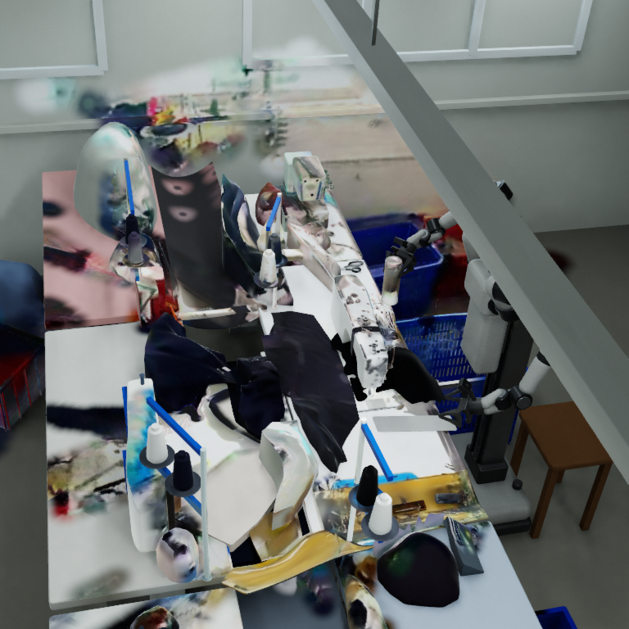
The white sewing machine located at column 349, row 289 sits 3.58m from the camera.
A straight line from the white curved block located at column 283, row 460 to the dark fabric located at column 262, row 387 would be 0.45m long.
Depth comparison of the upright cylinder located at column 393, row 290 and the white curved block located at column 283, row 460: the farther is the upright cylinder.
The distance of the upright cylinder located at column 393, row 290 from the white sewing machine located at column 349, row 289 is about 0.17m.
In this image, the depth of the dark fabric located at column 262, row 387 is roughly 3.37m.
